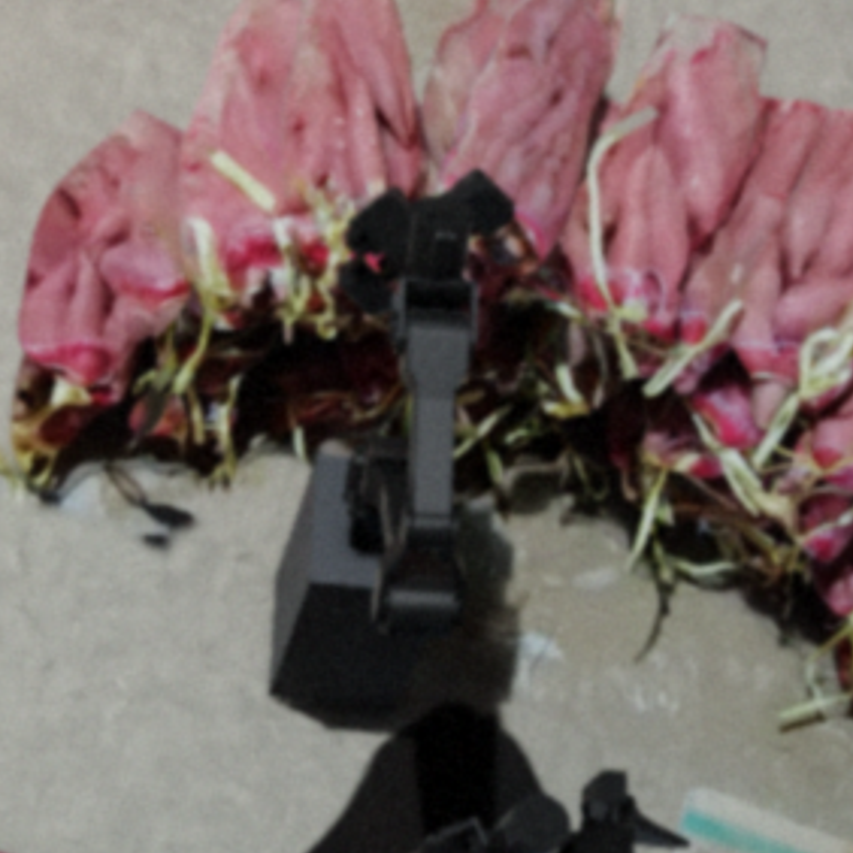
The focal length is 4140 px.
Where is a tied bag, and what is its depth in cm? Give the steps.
Position in the image: (630, 179)
Edges: (595, 313), (731, 24)
Size in pixels = sqrt((731 - 595)^2 + (313 - 24)^2) = 319 px
True size ≈ 34.9 cm
Distance from the camera = focal length * true size / size in pixels = 4140 * 34.9 / 319 = 452.9 cm
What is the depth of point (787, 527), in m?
4.397
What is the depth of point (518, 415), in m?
4.561
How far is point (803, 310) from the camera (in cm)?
422.8
